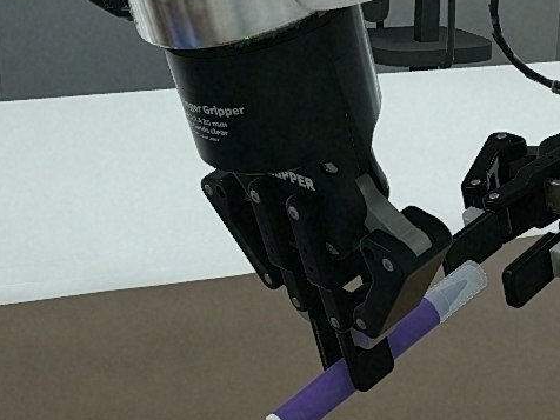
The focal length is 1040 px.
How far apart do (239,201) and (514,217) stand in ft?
0.555

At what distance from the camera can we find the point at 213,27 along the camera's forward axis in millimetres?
339

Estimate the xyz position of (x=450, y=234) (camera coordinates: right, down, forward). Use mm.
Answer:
(63, 9, 382)

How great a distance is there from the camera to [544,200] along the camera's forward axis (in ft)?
1.765

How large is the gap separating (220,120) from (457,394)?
1.443 ft

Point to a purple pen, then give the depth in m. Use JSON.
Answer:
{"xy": [300, 411], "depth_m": 0.444}

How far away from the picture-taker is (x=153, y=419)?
0.723m

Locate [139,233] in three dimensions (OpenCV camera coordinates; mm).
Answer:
(-144, 24, 1071)

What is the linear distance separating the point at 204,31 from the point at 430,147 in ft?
3.447

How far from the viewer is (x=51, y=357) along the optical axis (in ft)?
2.665

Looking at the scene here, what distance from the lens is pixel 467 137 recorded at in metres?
1.417

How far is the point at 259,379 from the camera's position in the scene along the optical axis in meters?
0.774

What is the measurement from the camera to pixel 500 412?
0.725 m

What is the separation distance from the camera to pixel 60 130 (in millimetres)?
1461
